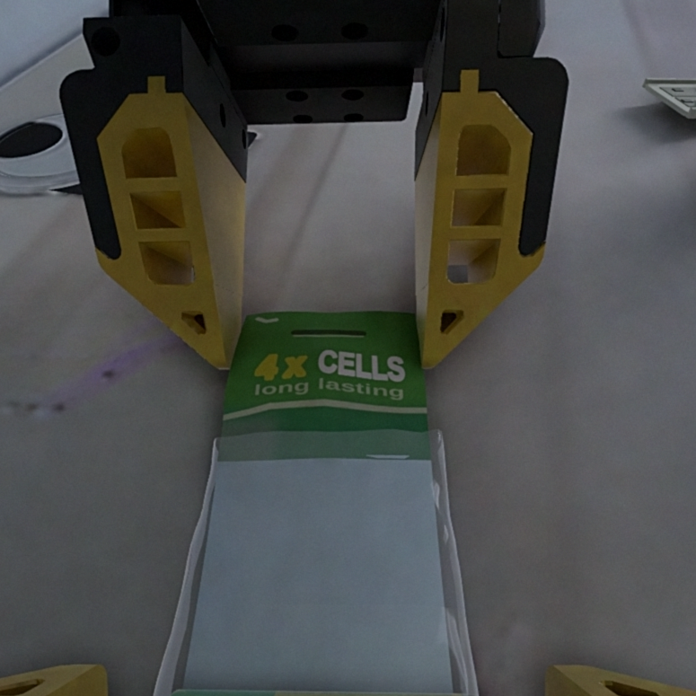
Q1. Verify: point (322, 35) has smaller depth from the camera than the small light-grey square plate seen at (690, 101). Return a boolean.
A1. true

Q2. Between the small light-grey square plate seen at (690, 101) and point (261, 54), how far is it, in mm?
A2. 189 millimeters

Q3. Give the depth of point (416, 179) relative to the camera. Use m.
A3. 0.157 meters

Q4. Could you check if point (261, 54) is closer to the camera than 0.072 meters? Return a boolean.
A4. false

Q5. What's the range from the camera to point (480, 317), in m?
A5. 0.121 meters

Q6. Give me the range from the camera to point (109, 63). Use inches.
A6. 4.1 inches

